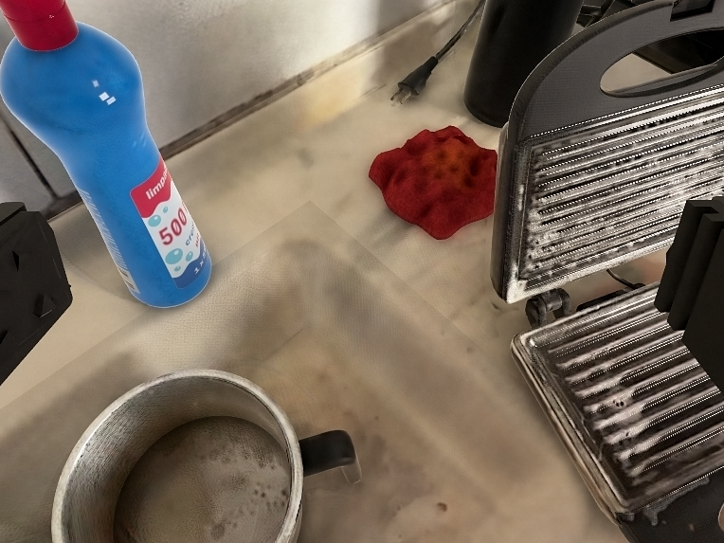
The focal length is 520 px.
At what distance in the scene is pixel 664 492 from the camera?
326 millimetres

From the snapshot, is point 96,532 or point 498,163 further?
point 96,532

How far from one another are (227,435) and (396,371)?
0.155m

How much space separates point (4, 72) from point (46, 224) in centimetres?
25.3

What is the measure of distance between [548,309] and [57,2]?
1.153 feet

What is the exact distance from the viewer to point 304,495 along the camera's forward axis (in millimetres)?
452

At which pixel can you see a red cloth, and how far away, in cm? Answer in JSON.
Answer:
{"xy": [443, 170], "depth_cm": 48.6}

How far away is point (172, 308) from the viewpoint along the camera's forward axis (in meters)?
0.433

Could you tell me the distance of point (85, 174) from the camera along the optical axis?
30.9 centimetres

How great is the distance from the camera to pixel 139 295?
416mm

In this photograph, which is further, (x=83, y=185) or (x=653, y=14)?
(x=83, y=185)

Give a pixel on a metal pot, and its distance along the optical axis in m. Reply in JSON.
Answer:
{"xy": [226, 437], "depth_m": 0.431}

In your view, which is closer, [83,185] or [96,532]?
[83,185]

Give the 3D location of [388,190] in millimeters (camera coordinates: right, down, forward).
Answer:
(25, -77, 496)

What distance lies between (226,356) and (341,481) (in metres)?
0.152

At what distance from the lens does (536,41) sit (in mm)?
473

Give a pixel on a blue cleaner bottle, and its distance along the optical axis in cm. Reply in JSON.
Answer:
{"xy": [94, 119], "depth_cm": 27.2}

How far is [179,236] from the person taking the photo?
0.381m

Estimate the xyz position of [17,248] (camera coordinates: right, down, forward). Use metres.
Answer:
(-0.042, -0.003, 0.065)

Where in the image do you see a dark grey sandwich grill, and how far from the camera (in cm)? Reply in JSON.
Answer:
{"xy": [555, 201], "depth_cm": 34.4}

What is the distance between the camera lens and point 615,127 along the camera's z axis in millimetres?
330

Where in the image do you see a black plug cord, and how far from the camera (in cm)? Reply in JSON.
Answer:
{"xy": [417, 83], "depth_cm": 55.9}
